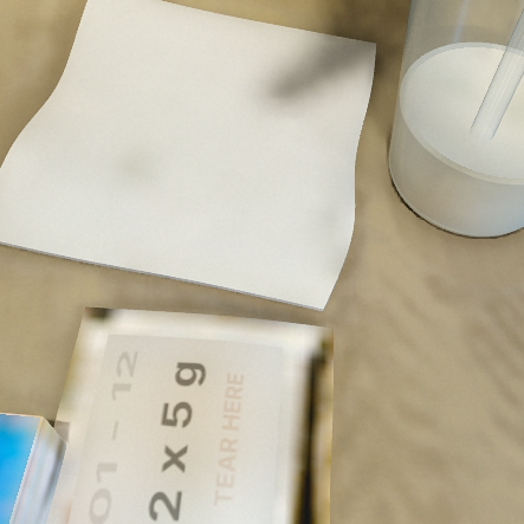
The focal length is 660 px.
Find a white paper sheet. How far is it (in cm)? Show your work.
Position in the image: (234, 127)
Edge pixels: (36, 113), (354, 178)
Apparent size = sqrt((354 - 36)**2 + (178 - 113)**2) = 325 px
True size ~ 11.6 cm
Depth = focal length * true size / apparent size = 660 * 11.6 / 325 = 23.6 cm
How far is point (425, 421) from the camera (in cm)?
19.7
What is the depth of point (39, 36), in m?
0.267
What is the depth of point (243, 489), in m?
0.173
